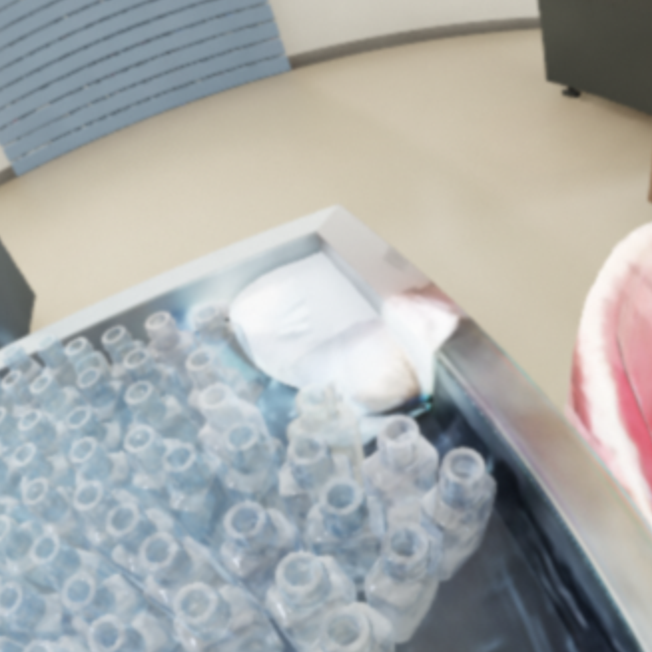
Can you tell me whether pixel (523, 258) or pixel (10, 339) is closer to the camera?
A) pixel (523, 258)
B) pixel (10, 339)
B
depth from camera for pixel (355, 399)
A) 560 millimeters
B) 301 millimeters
B
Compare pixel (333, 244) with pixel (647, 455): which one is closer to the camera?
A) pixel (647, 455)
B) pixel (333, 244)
A
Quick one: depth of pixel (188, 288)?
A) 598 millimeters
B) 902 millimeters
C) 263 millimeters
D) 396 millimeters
D
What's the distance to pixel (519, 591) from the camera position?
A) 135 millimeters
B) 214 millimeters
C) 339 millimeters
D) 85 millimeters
B
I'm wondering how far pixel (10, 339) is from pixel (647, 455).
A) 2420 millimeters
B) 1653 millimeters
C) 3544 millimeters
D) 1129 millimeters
B
